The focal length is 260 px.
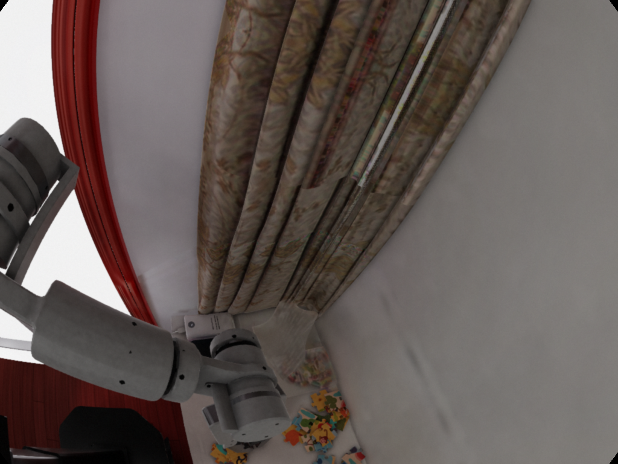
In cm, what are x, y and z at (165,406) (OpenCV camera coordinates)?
(-72.9, 88.9, 98.1)

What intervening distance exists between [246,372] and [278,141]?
0.275 metres

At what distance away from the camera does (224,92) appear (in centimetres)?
28.0

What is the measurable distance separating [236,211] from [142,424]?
1055 mm

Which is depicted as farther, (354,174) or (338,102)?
(354,174)

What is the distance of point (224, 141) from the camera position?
0.322 meters

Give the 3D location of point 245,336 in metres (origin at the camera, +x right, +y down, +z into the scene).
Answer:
(-0.076, 0.126, 0.290)

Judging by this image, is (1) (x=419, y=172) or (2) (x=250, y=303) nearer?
(1) (x=419, y=172)

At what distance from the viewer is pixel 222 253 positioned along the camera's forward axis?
0.466 meters

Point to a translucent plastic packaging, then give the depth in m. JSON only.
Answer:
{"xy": [280, 353], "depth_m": 0.632}

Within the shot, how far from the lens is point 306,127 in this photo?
0.978 ft

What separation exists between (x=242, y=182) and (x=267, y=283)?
1.042 ft

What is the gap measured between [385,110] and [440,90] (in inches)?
3.58

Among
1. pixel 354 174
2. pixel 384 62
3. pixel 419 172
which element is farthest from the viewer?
pixel 354 174

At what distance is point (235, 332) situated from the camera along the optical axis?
0.290 meters

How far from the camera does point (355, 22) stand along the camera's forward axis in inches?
8.26

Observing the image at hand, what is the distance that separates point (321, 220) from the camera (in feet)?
1.641

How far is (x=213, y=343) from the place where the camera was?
28.3 centimetres
